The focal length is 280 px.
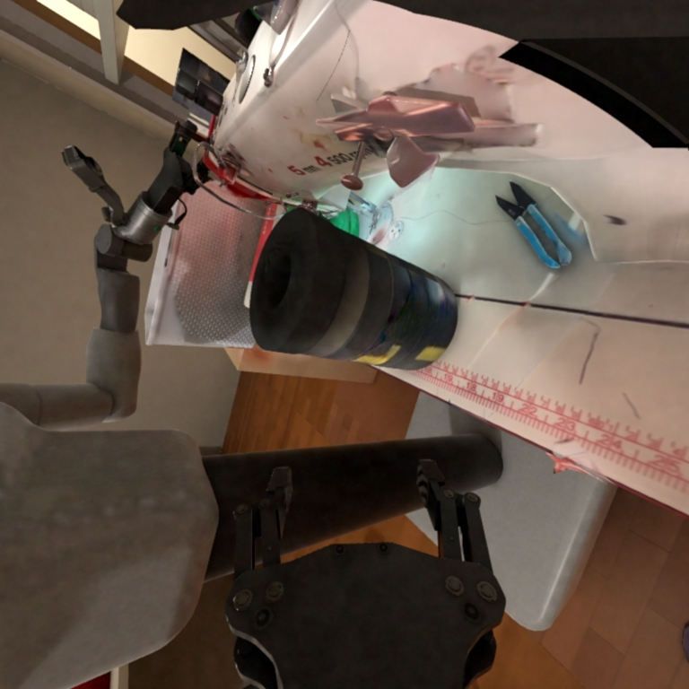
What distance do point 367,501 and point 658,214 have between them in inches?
16.47

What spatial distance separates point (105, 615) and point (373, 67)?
381 millimetres

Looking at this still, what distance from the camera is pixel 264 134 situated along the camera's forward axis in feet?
0.66

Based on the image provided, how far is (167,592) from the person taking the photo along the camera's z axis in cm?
23.6

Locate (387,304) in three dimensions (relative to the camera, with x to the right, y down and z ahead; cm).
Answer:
(3.4, -3.2, 22.6)

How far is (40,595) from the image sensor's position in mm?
185

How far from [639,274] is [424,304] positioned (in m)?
0.14

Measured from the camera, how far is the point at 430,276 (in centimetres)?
28.0

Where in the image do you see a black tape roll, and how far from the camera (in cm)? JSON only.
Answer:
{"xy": [320, 306], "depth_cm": 19.2}

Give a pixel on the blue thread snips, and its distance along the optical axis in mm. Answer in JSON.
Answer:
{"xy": [527, 200], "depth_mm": 252}

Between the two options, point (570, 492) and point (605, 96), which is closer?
point (605, 96)

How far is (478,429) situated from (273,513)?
759mm

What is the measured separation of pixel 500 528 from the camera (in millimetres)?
687

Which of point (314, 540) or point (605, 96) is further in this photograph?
point (314, 540)

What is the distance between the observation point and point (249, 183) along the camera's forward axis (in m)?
0.30

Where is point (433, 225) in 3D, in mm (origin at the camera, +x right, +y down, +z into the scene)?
(104, -139, 333)

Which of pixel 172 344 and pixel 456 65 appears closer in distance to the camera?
pixel 456 65

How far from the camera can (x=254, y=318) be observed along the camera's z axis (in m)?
0.25

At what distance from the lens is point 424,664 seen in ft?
0.25
